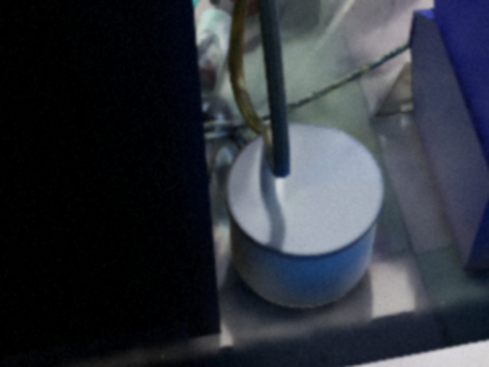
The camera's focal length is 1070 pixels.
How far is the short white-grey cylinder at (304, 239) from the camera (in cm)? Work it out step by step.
Physical size ≈ 14.6 cm
Opposite edges: (304, 122), (304, 306)
Size in the image = 306 − 122 = 184 px
Depth = focal length × physical size / size in the image = 1070 × 14.6 / 184 = 84.9 cm
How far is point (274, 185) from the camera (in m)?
0.817
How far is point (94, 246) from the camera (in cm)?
71.0
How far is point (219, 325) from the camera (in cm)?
84.8
